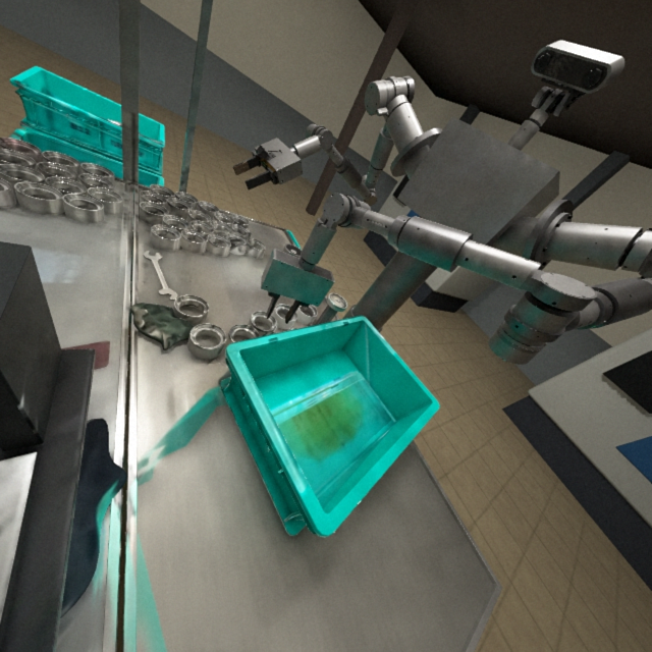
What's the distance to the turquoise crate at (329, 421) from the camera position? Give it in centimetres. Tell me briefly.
Estimated at 55.5 centimeters.
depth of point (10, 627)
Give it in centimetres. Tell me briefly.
Estimated at 18.7 centimeters.
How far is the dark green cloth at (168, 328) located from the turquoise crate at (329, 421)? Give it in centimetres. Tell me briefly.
approx 41.1 centimeters
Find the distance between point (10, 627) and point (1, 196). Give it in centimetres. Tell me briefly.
Around 76.4 centimeters, point to point.
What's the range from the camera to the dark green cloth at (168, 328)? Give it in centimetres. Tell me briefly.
Looks like 49.6 centimeters.
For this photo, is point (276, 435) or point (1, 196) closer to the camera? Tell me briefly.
Point (276, 435), I think.
